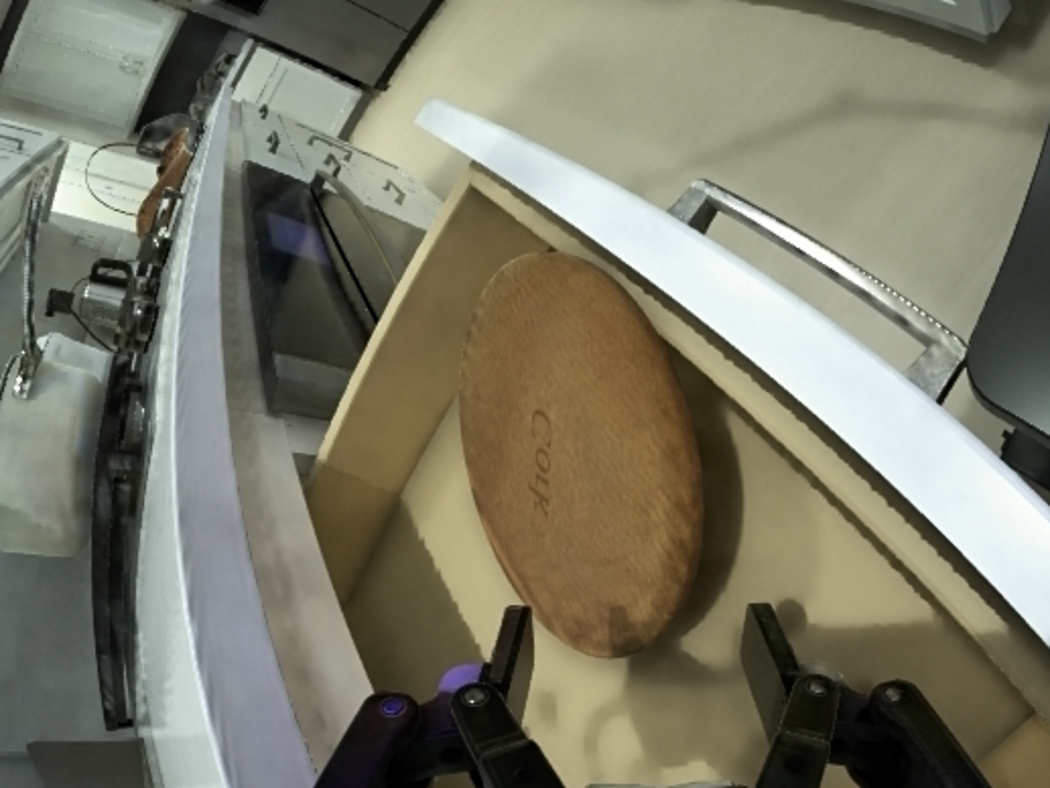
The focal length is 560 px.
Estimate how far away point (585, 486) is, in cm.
22.2
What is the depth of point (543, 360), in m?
0.23
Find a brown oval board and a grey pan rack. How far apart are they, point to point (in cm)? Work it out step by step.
Brown oval board: pixel (573, 524), depth ≈ 23.6 cm
Grey pan rack: pixel (108, 770), depth ≈ 38.6 cm
Difference across the image ≈ 65.4 cm
Depth difference = 38.6 - 23.6 = 15.0 cm
Straight-line distance = √(difference across the image² + depth difference²) = √(65.4² + 15.0²) = 67.1 cm
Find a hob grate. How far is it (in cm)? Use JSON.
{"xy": [112, 504], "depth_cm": 32.8}
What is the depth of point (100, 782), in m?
0.39
